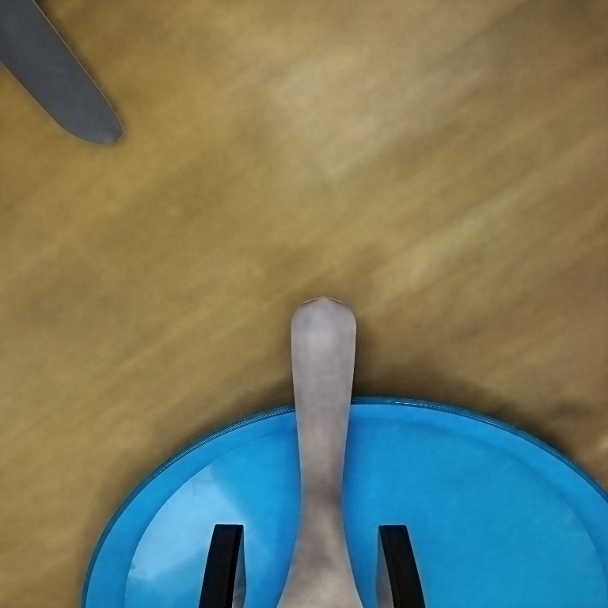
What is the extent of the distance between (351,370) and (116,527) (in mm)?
86

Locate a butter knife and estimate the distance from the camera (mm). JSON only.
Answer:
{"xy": [38, 70], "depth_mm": 138}

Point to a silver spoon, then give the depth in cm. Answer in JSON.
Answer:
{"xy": [316, 536], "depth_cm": 16.4}

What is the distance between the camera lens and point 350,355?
13.9 centimetres

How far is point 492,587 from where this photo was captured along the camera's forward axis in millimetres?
177

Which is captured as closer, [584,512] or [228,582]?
[228,582]

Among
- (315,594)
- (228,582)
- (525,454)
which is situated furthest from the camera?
(315,594)

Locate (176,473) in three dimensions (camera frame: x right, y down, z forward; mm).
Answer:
(-37, 49, 162)

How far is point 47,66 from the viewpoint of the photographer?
5.42 inches

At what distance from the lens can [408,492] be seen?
16.7cm

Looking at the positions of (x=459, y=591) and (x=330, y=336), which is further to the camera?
(x=459, y=591)

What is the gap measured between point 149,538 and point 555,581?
0.127 metres

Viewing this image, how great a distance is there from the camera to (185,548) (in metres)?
0.176

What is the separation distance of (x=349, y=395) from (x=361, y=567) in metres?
0.068

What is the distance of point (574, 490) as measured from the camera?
0.161m

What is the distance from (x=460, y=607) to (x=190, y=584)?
0.282 ft

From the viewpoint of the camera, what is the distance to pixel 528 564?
6.87 inches

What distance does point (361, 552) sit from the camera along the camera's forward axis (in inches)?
6.86

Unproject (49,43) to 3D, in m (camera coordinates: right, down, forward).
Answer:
(-0.061, -0.063, 0.136)
